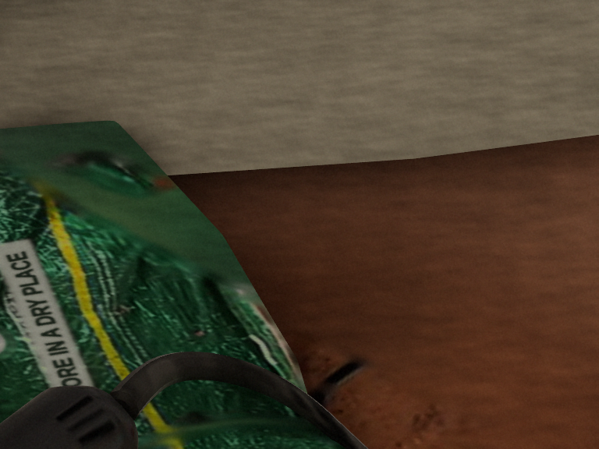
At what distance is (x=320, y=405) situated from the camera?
1.108 meters

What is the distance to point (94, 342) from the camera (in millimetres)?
1175

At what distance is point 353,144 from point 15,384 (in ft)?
1.053

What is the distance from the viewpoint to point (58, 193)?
1.303 metres

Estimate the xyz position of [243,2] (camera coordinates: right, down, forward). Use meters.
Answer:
(-0.038, -0.152, 1.517)

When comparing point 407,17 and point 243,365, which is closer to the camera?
point 243,365

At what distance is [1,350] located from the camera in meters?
1.157

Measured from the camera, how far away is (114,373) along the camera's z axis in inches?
45.36

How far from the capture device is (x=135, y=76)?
1.427 m

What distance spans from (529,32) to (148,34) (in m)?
0.253

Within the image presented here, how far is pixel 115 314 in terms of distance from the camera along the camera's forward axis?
47.26 inches

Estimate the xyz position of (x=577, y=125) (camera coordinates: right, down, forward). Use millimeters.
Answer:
(173, -62, 1377)

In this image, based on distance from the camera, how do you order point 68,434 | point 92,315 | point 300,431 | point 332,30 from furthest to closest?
point 332,30 → point 92,315 → point 300,431 → point 68,434

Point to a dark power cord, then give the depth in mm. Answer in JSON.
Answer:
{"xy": [236, 371], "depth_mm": 1114}

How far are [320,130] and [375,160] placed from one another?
4.8cm

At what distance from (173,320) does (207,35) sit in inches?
12.91

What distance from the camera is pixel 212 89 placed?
1.416 meters
